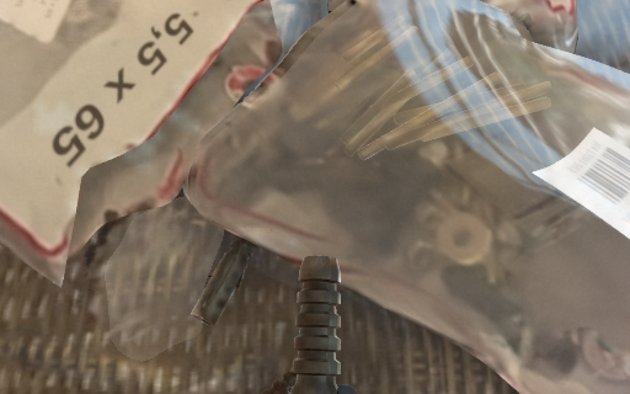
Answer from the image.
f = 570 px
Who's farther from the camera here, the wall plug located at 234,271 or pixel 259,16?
pixel 259,16

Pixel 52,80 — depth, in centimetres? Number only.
20.6

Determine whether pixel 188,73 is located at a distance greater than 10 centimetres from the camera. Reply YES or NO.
YES

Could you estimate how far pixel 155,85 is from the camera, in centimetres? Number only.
20.2

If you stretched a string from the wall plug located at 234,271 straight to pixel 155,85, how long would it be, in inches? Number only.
2.9

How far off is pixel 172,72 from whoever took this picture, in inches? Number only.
8.0

